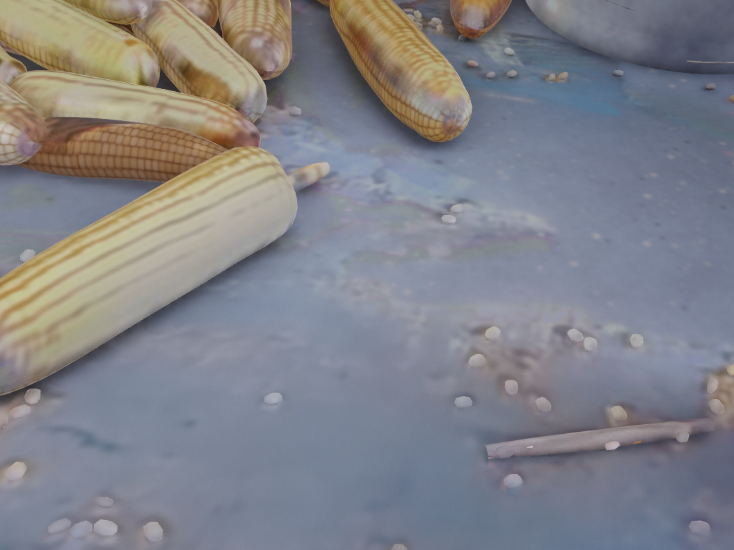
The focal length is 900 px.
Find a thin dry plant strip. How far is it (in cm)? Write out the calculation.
Pixel: (552, 446)
Opposite edges: (487, 452), (713, 426)
Apparent size = √((713 − 487)² + (452 − 426)²) = 227 px
Real size ≈ 11.6 cm
Depth = focal length × real size ÷ apparent size = 900 × 11.6 ÷ 227 = 46.0 cm
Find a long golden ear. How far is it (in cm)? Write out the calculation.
Pixel: (429, 98)
Opposite edges: (369, 84), (425, 34)
Apparent size = √((425 − 369)² + (84 − 34)²) = 75 px
Real size ≈ 5.2 cm
Depth = focal length × real size ÷ apparent size = 900 × 5.2 ÷ 75 = 62.4 cm
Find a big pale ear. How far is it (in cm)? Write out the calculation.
Pixel: (53, 293)
Opposite edges: (119, 208), (174, 300)
Apparent size = √((174 − 119)² + (300 − 208)²) = 107 px
Real size ≈ 5.3 cm
Depth = focal length × real size ÷ apparent size = 900 × 5.3 ÷ 107 = 44.6 cm
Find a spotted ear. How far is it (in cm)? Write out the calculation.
Pixel: (252, 5)
Opposite edges: (217, 5), (290, 3)
Apparent size = √((290 − 217)² + (5 − 3)²) = 73 px
Real size ≈ 5.3 cm
Depth = focal length × real size ÷ apparent size = 900 × 5.3 ÷ 73 = 65.3 cm
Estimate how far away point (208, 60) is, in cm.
57.9
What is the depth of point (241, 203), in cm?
47.9
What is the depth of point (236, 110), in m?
0.58
